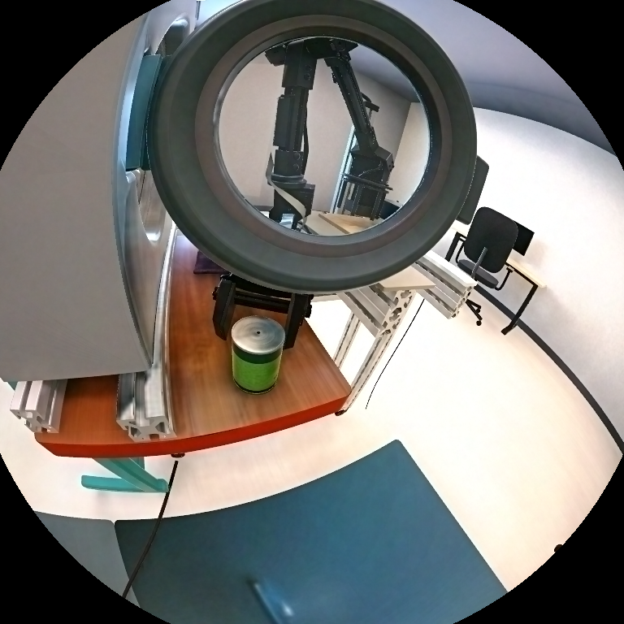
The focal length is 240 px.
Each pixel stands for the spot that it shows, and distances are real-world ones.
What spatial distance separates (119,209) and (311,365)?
0.712 ft

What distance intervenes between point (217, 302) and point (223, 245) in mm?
87

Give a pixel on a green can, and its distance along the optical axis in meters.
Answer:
[267, 338], 0.181 meters

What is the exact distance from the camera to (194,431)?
155mm

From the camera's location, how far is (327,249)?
15.2 cm

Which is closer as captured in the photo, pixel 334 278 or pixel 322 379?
pixel 334 278

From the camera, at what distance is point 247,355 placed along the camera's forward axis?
0.169m

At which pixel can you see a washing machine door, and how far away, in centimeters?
(317, 176), 13.1 centimeters

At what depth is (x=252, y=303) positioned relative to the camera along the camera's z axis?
0.226 m

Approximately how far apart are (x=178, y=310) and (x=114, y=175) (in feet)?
0.703

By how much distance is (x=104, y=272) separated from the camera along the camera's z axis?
3.64 inches

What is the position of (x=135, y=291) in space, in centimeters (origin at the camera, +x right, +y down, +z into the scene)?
(-11.5, -1.4, 12.4)

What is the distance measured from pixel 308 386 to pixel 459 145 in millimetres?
246

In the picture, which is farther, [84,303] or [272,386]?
[272,386]

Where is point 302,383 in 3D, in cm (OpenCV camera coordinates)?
(-0.9, 6.9, 22.3)

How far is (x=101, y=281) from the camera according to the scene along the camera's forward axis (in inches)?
3.70

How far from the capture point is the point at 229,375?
0.209 m

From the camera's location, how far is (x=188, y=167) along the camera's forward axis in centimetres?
9.8

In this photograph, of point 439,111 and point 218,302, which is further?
point 218,302
